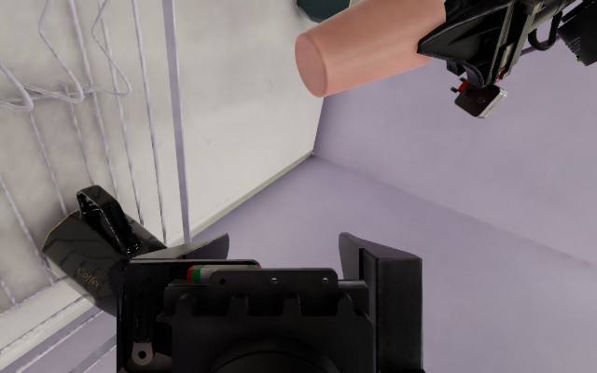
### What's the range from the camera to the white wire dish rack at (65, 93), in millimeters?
It's about 225 millimeters away.

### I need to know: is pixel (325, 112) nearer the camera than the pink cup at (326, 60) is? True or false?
false

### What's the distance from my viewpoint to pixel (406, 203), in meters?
0.776 meters from the camera.

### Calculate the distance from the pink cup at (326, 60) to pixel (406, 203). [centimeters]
Roughly 63.7 centimeters in a straight line.

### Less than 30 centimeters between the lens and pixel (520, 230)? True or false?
false

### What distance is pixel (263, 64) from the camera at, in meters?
Pixel (263, 64) sits about 0.489 meters away.

